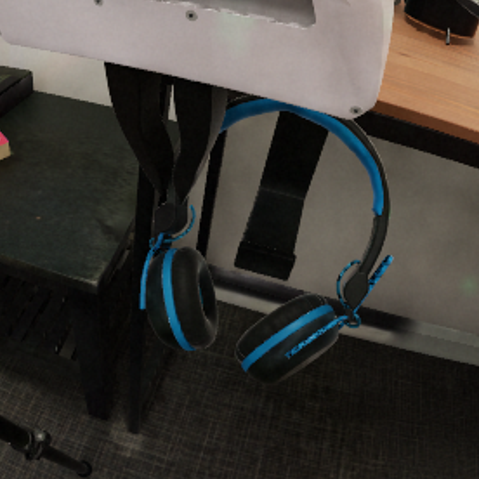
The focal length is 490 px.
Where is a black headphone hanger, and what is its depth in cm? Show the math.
Position in the image: (287, 153)
Opposite edges: (258, 188), (303, 201)
Apparent span = sqrt((303 - 258)**2 + (201 - 188)**2) = 47 px
Physical span ~ 3.8 cm
Depth = focal length * physical span / apparent span = 490 * 3.8 / 47 = 39.6 cm
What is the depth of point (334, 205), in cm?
89.8
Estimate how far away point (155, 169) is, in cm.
27.6
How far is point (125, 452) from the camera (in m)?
0.808
